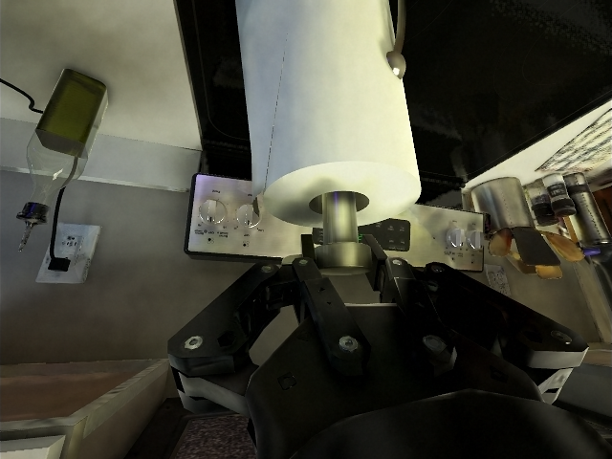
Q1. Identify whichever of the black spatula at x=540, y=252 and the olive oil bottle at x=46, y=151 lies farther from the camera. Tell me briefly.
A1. The black spatula.

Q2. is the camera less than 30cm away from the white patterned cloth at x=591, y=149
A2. nope

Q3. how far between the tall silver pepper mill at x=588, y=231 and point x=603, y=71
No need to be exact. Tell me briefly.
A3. It's about 44cm.

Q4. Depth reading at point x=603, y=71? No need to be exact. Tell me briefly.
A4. 40cm, roughly.

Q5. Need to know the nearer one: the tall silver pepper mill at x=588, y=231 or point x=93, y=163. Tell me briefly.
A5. Point x=93, y=163 sits closer.

